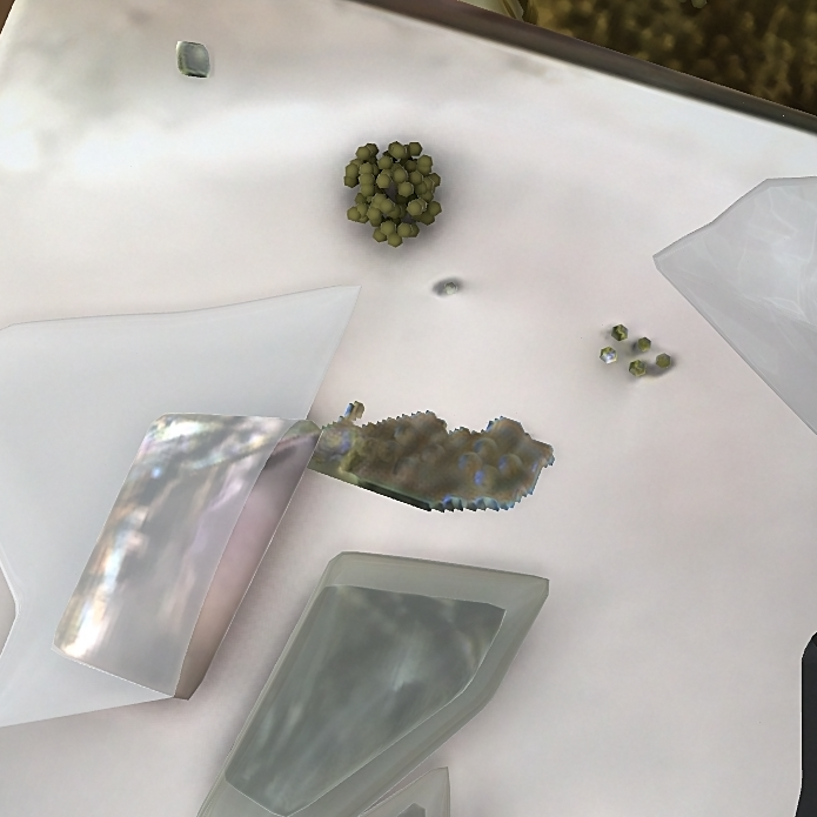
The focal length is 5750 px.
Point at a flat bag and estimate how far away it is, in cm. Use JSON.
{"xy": [141, 471], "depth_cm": 166.0}
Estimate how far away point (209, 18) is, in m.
1.740
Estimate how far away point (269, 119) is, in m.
1.728
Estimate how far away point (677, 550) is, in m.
1.679
